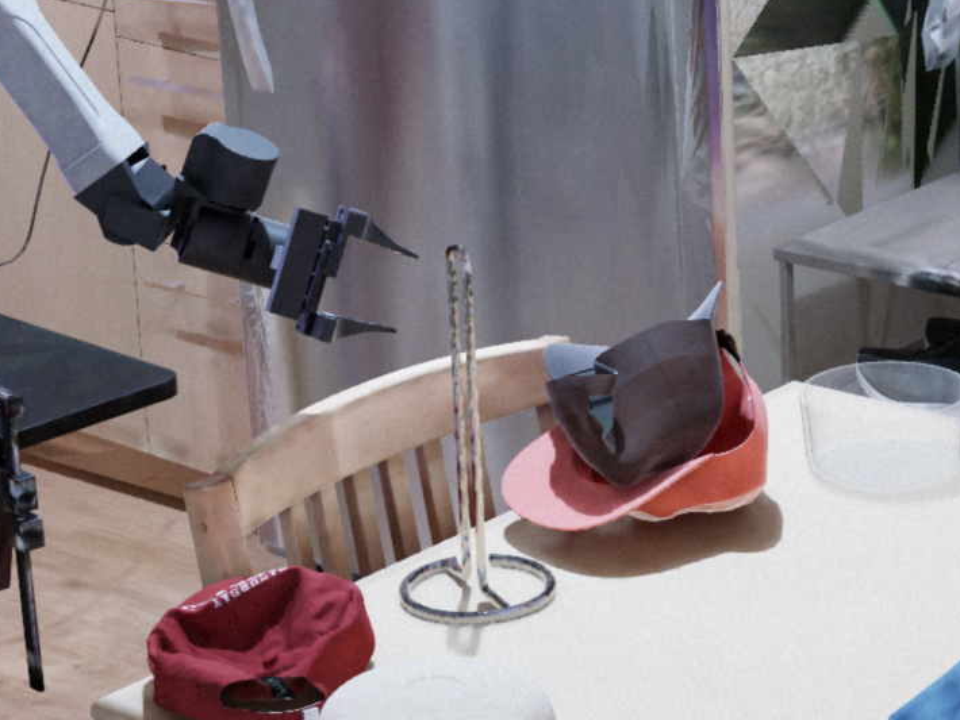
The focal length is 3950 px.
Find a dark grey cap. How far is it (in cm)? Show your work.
Position in the image: (672, 370)
Edges: (561, 425), (721, 366)
Size in pixels = √((721 - 561)² + (425 - 366)²) = 171 px
Actual size ≈ 15.2 cm
Distance = focal length · actual size / size in pixels = 3950 · 15.2 / 171 = 351.1 cm
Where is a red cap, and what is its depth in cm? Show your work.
Position in the image: (244, 623)
Edges: (146, 643), (375, 643)
Size in pixels = 375 - 146 = 229 px
Actual size ≈ 18.3 cm
Distance = focal length · actual size / size in pixels = 3950 · 18.3 / 229 = 315.7 cm
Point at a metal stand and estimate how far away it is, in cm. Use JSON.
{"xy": [464, 527], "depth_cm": 329.5}
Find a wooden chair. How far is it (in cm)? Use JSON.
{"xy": [349, 442], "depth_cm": 346.6}
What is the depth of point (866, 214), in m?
4.82
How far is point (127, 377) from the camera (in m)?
3.57
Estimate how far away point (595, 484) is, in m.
3.39
